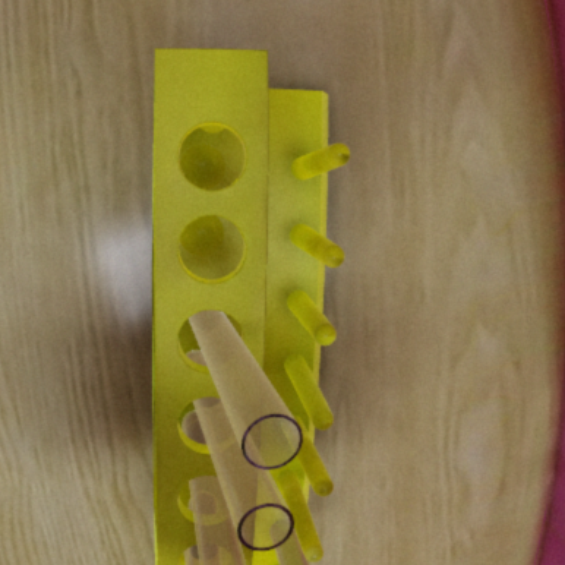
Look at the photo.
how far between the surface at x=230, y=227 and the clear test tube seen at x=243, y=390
approximately 136 mm

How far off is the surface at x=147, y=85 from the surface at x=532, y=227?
approximately 221 mm

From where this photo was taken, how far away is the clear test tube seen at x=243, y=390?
approximately 141 mm

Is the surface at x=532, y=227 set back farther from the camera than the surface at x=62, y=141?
yes

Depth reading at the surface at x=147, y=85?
approximately 258 mm

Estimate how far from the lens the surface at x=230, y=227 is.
approximately 264 mm

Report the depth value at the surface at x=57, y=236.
approximately 263 mm

